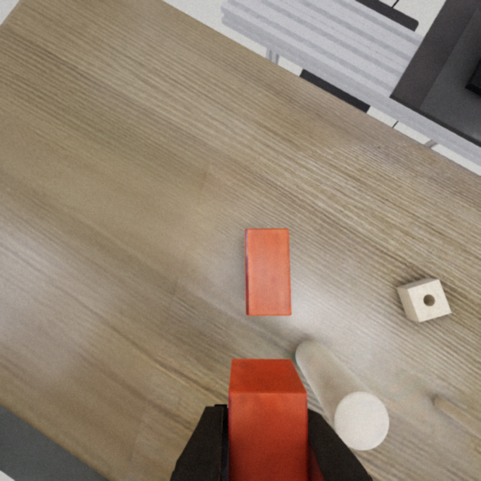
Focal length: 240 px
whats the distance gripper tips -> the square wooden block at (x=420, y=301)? about 174 millimetres
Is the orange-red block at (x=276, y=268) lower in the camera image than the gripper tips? no
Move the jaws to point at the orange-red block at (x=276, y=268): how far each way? right 14 millimetres, up 72 millimetres
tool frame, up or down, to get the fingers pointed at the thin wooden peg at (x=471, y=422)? down
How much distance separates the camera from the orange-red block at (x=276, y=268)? about 166 millimetres
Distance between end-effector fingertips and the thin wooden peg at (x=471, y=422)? about 180 millimetres
